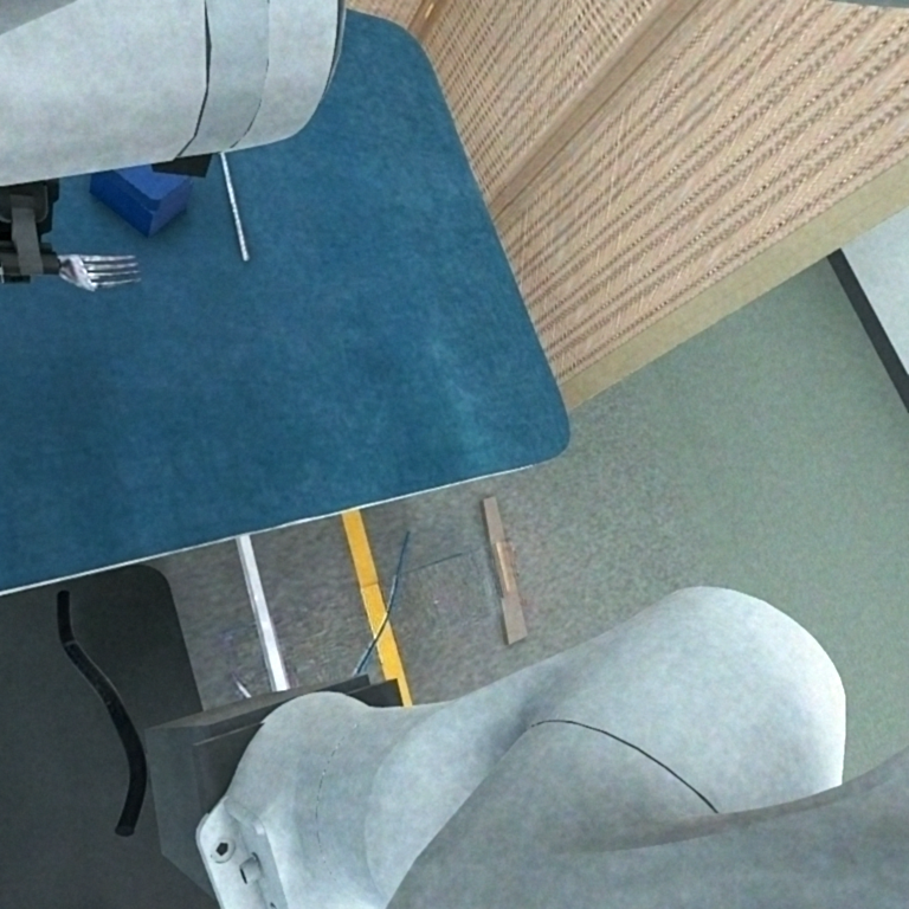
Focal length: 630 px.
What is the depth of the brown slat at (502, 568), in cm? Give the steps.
True size ≈ 35.7 cm
Edges: (490, 497), (516, 641)
Apparent size = √((516 − 490)² + (641 − 497)²) = 146 px
Distance from the camera = focal length × true size / apparent size = 630 × 35.7 / 146 = 154.0 cm
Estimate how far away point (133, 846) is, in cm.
87.9
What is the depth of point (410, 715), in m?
0.349
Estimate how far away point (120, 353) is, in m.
0.553
